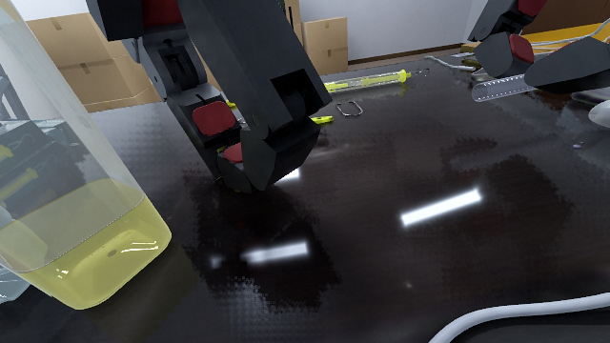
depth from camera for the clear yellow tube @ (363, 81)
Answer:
16.6 inches
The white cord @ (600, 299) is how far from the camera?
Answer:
4.4 inches
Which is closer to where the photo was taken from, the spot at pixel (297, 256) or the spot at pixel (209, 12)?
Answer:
the spot at pixel (209, 12)
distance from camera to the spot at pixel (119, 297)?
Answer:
6.0 inches
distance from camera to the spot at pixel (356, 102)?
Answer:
15.1 inches
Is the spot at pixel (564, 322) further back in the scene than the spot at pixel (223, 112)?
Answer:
no
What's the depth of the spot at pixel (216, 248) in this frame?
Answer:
6.9 inches
